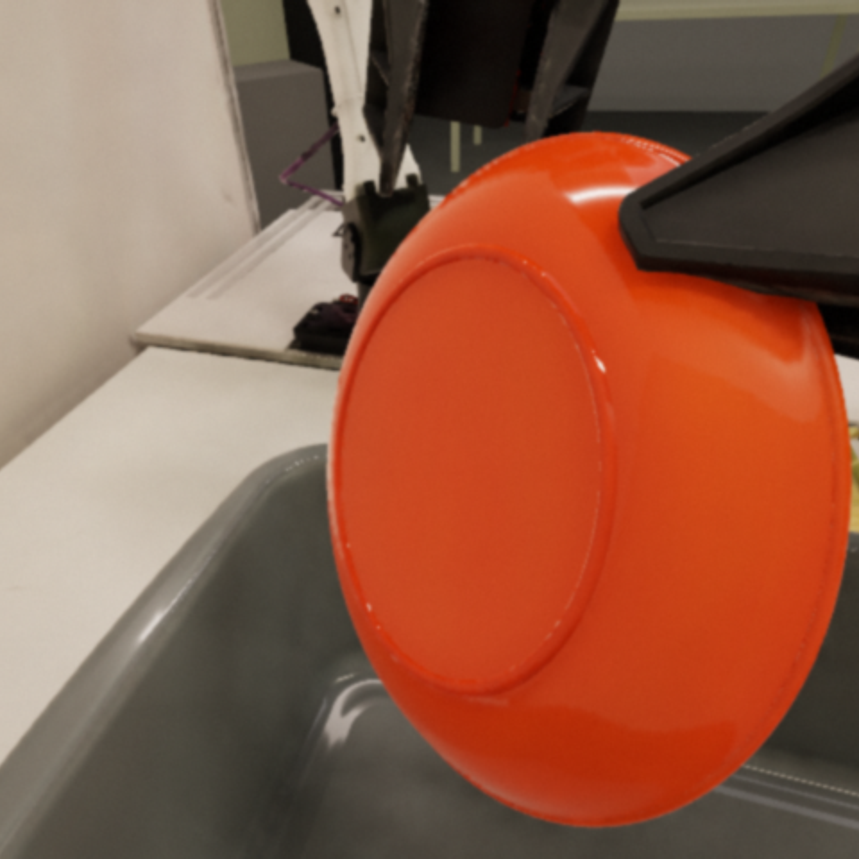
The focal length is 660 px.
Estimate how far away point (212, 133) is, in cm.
85.3
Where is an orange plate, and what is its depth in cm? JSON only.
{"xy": [650, 457], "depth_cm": 10.5}
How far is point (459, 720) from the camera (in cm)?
14.1
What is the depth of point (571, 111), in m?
0.271
